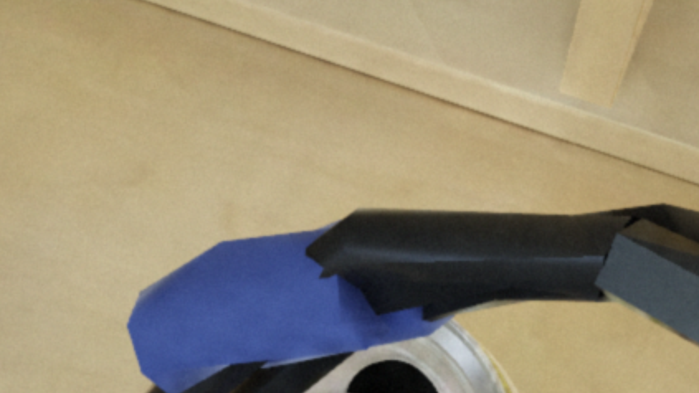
- Distance from the point at (x=42, y=197) to the point at (x=10, y=149) (inches)? Roughly is fine. Write numbers in words.
- One inch.
- distance from camera to the point at (x=10, y=149) (inches)? Roughly is fine. Write numbers in words.
- Fourteen inches.
- The point at (x=385, y=2) to the point at (x=63, y=2), how far (inches)? Roughly is fine. Write numbers in words.
- Five inches.
- Is the point at (x=478, y=14) more than 20 inches from where the picture was taken?
- No.
- Quick one: the point at (x=385, y=2) nearer the lens than the point at (x=633, y=370)?
- No.
- What depth does the camera see the point at (x=2, y=203) at (inches)? Roughly is fine. Write numbers in words.
- Thirteen inches.
- How far into the scene is the point at (x=63, y=2), counting from the camera (inches)? Roughly is fine. Write numbers in words.
- Fifteen inches.
